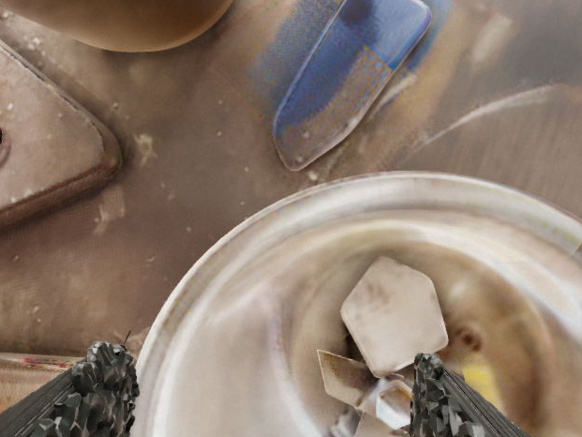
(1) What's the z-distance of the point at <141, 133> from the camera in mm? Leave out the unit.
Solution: 243
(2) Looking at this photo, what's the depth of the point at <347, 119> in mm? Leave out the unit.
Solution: 220
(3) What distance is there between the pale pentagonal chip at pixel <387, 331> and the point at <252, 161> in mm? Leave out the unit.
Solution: 98
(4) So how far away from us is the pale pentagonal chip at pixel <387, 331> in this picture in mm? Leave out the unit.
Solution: 175
